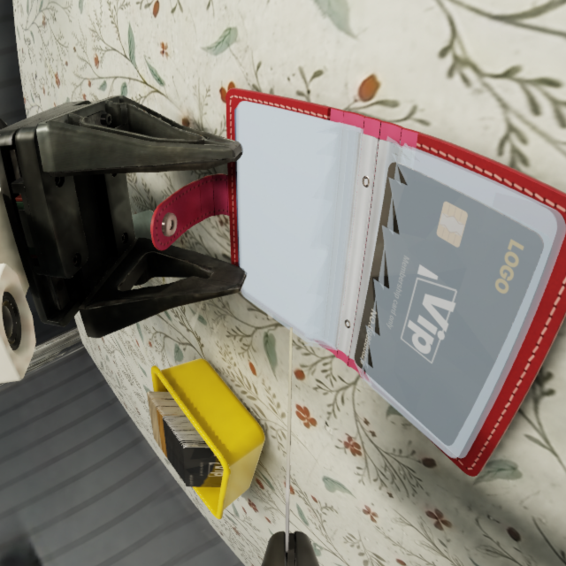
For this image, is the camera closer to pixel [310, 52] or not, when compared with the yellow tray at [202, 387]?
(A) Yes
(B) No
A
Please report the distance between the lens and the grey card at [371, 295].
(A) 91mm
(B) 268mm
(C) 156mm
C
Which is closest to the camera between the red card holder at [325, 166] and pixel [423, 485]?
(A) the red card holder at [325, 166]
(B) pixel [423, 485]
A
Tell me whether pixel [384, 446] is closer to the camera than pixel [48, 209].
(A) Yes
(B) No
B
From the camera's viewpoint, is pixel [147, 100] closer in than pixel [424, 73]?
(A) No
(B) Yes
A
